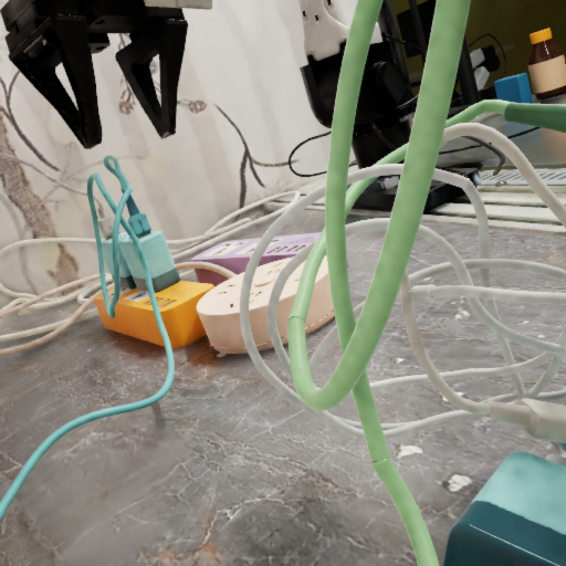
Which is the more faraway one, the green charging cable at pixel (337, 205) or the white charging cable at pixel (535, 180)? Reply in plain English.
The more distant is the white charging cable.
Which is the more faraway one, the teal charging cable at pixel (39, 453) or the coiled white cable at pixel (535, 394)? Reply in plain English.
The more distant is the teal charging cable.
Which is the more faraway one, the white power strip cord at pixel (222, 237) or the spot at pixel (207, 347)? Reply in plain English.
The more distant is the white power strip cord at pixel (222, 237).
